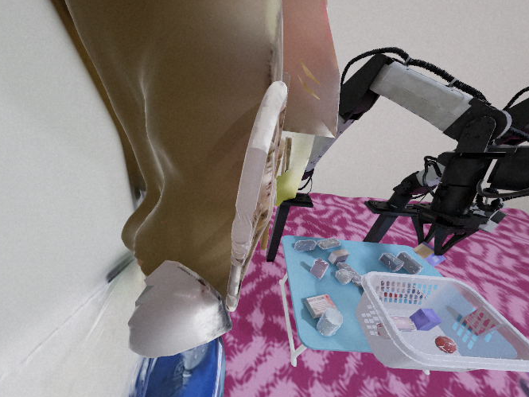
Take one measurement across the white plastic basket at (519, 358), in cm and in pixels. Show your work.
Actual size ≈ 21.9 cm
Edges: (447, 371), (454, 279)
Size in pixels = sqrt((454 - 447)^2 + (371 - 279)^2) = 92 px
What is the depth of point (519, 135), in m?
0.334
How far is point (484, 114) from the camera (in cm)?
31.5
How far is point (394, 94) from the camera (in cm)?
40.3
